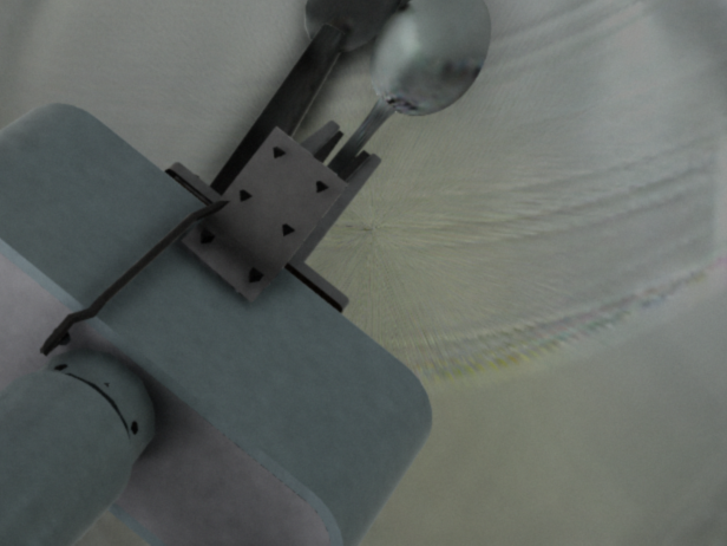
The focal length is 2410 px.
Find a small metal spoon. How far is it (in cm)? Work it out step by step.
Pixel: (419, 77)
Opposite edges: (371, 49), (435, 113)
Apparent span = √((435 - 371)² + (113 - 49)²) = 91 px
Real span ≈ 3.1 cm
Depth = focal length · real span / apparent span = 2410 · 3.1 / 91 = 82.1 cm
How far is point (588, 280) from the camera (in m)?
0.87
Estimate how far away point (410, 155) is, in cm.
87.8
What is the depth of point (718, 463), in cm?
85.7
